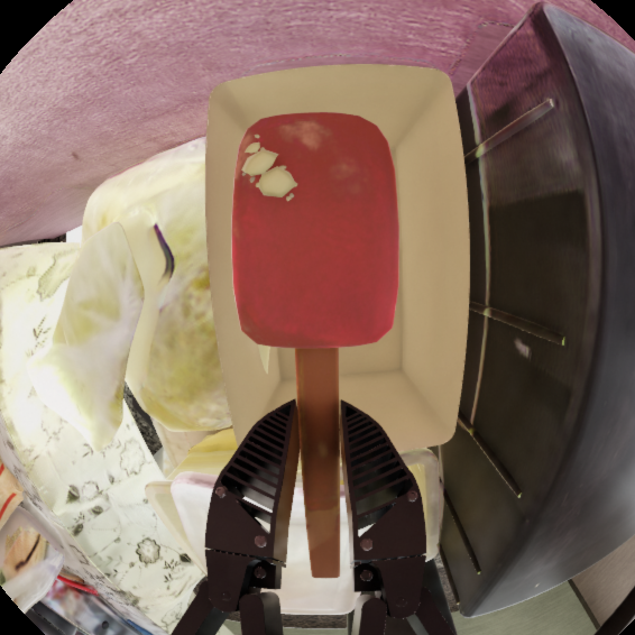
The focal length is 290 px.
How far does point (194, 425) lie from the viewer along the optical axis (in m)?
0.269

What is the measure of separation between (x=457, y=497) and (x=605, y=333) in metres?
0.213

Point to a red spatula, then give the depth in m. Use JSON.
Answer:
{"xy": [294, 259], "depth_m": 0.097}

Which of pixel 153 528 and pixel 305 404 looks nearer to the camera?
pixel 305 404

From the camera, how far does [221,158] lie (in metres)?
0.185

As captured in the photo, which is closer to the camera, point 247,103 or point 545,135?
point 545,135

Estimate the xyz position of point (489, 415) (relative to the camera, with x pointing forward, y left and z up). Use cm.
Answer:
(17.2, -12.3, -6.9)

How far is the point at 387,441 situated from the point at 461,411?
16.8 centimetres

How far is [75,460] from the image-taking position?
0.296 metres

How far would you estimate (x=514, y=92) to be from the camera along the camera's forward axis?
100 mm

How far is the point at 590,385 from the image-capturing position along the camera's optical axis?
0.084 meters

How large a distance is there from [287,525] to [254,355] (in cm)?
18.1

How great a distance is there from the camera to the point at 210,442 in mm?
316

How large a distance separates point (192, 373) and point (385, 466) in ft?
0.681

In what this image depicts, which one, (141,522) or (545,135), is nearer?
(545,135)

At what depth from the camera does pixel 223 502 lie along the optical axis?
0.253 feet

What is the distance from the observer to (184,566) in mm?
383

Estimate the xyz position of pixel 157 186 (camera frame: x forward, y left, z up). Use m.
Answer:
(0.211, 0.142, 0.116)
